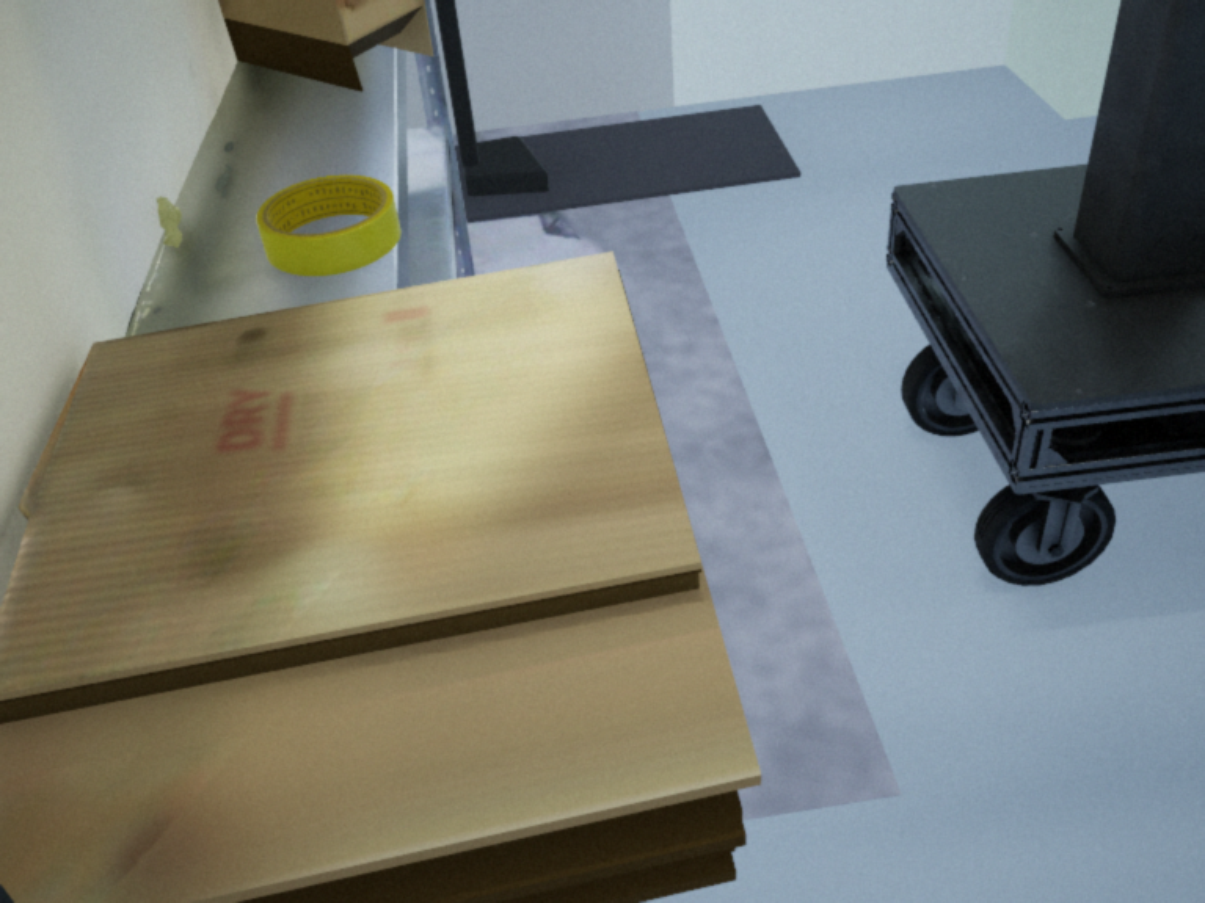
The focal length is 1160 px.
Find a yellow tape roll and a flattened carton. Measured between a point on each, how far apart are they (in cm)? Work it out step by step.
Yellow tape roll: pixel (316, 206), depth ≈ 87.5 cm
Flattened carton: pixel (361, 747), depth ≈ 44.2 cm
Difference in the image plane ≈ 32.2 cm
Depth difference = 87.5 - 44.2 = 43.3 cm
Total distance = sqrt(difference in the image plane^2 + depth difference^2) = sqrt(32.2^2 + 43.3^2) = 54.0 cm
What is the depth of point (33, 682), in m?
0.455
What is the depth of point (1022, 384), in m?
1.378
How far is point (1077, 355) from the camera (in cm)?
141.5
